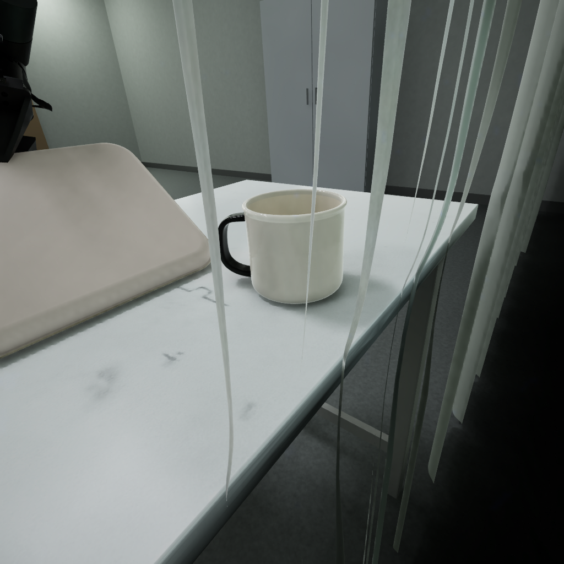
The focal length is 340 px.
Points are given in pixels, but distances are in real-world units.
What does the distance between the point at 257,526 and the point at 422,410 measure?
57.0cm

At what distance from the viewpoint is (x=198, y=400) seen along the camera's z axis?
0.214m

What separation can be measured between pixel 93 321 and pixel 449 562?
919 mm

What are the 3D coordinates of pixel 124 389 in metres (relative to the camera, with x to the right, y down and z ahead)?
(-0.105, 0.072, 0.226)

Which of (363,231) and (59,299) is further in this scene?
(363,231)

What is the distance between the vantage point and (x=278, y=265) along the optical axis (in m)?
0.288

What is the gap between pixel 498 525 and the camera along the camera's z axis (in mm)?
813

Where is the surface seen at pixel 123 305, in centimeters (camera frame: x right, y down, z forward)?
(-15.2, 2.3, 32.4)

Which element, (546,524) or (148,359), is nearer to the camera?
(148,359)

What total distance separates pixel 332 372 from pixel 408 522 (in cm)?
83.8

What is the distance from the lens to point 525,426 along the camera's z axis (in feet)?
3.438

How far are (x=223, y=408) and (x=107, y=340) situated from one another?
5.15 inches

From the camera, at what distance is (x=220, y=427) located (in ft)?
0.640

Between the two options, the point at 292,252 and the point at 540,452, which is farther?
the point at 540,452

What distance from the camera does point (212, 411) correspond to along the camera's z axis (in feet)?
0.675

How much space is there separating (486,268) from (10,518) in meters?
0.665

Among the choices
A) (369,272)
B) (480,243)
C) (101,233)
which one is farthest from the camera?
(480,243)

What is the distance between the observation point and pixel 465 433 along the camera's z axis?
40.84 inches

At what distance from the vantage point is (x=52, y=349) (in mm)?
269

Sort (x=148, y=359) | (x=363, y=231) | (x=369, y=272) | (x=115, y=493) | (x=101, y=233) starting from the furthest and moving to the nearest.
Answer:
(x=363, y=231) > (x=101, y=233) > (x=148, y=359) > (x=369, y=272) > (x=115, y=493)

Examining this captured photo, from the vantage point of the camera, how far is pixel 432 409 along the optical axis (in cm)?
112.2

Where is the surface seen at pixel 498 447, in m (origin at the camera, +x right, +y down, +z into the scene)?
(0.632, 0.484, 0.990)

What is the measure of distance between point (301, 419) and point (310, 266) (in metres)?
0.125
